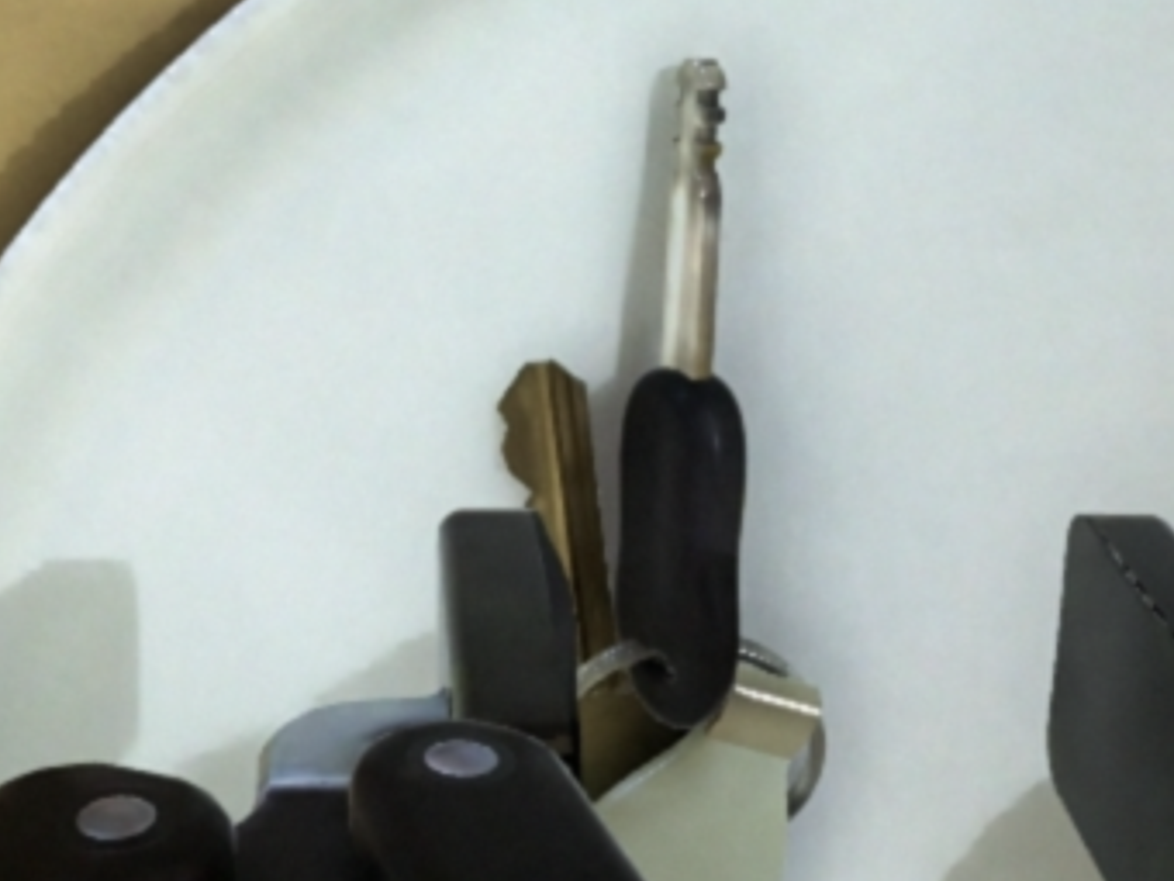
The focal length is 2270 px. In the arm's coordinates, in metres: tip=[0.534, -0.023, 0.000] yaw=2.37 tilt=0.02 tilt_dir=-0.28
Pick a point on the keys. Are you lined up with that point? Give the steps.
Keys: at (664, 730)
Going straight down, the gripper lands at: (739, 460)
Gap right in the image ≈ -0.004 m
Gap up in the image ≈ -0.032 m
Image right, in the arm's axes = (cos(yaw), sin(yaw)) = (cos(2.37), sin(2.37)) = (-0.717, 0.697)
Image up, in the arm's axes = (-sin(yaw), cos(yaw)) = (-0.697, -0.717)
Move = gap right * image right + gap up * image up = -0.004 * (-0.717, 0.697) + (-0.032) * (-0.697, -0.717) = (0.025, 0.020) m
Goal = tip + move = (0.534, -0.023) + (0.025, 0.020) = (0.559, -0.003) m
Distance to move = sqrt(0.025^2 + 0.020^2) = 0.032 m
Lined up (within 0.02 m)? 0.032 >= 0.02, so no
